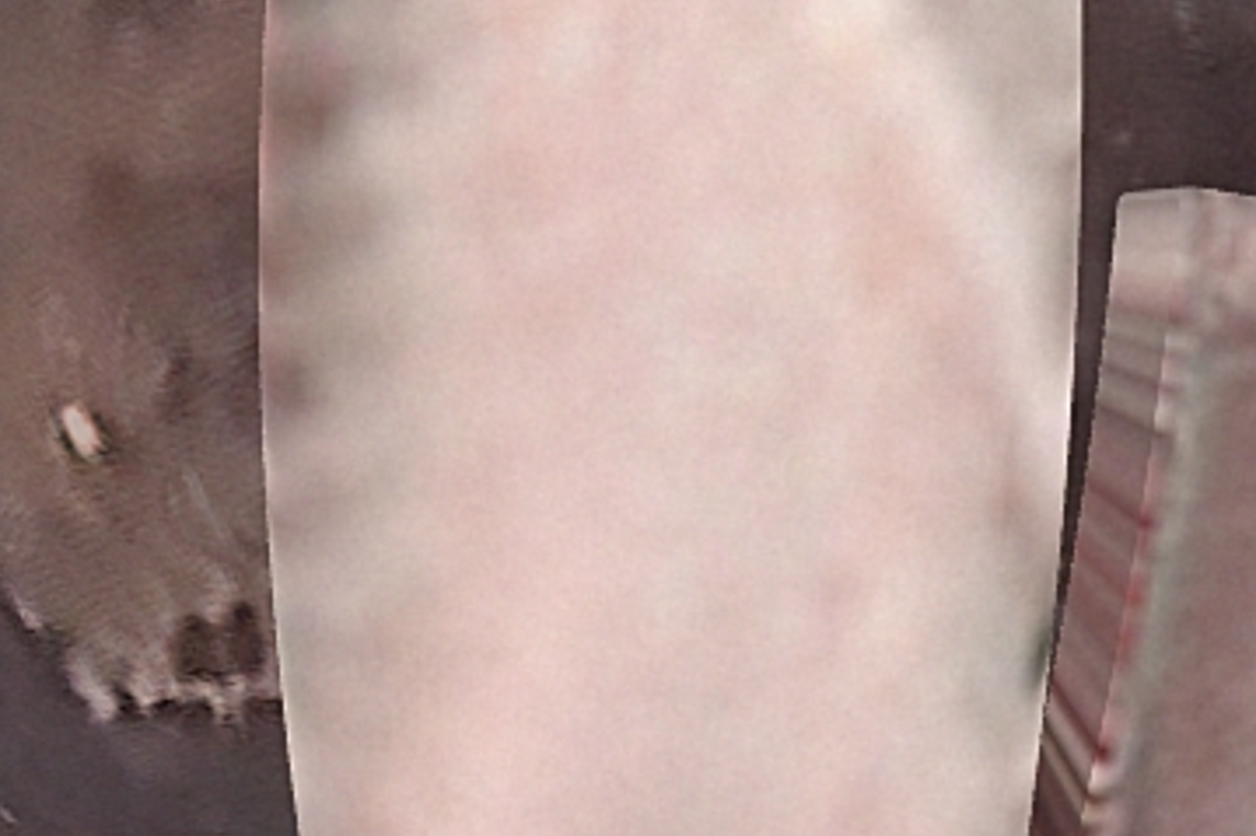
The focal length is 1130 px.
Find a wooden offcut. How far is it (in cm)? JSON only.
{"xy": [589, 71], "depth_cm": 6.2}
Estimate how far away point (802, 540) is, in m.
0.067
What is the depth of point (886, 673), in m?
0.068
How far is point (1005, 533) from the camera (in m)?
0.067
